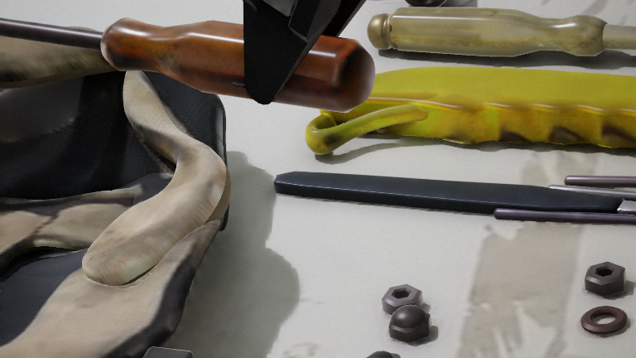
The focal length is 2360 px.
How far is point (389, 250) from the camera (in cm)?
70.3
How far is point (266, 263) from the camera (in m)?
0.707
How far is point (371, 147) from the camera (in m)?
0.761
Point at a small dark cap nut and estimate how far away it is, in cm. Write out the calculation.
Position in the image: (411, 316)
Edges: (391, 318), (430, 328)
Size in pixels = sqrt((430 - 391)^2 + (328 - 318)^2) = 40 px
True size: about 1.1 cm
Distance from the camera = focal length * true size / size in pixels = 2360 * 1.1 / 40 = 64.9 cm
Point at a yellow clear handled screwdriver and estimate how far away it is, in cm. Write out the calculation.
Position in the image: (448, 31)
Edges: (501, 8), (501, 56)
Size in pixels = 56 - 8 = 48 px
True size: about 1.6 cm
Distance from the camera = focal length * true size / size in pixels = 2360 * 1.6 / 48 = 78.7 cm
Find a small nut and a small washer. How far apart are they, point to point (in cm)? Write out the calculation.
Small nut: at (603, 281), depth: about 66.2 cm
Small washer: at (614, 326), depth: about 64.7 cm
Difference across the image: about 1.2 cm
Depth difference = 66.2 - 64.7 = 1.5 cm
Total distance = sqrt(difference across the image^2 + depth difference^2) = sqrt(1.2^2 + 1.5^2) = 1.9 cm
